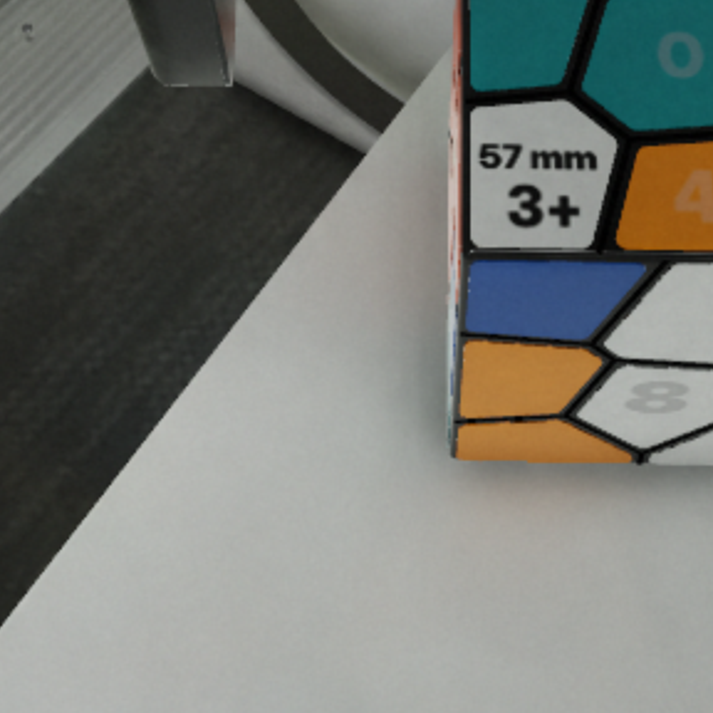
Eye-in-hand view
depth of the puzzle cube seen at <617, 295>:
201 mm
the spot at <45, 706>/the spot at <266, 266> closer to camera:
the spot at <45, 706>
proximity winner the spot at <637, 345> vs the spot at <28, 293>:
the spot at <637, 345>
the spot at <637, 345> / the puzzle cube seen at <617, 295> distance:
13 mm
range the spot at <221, 278> to the spot at <491, 711>:
983 mm
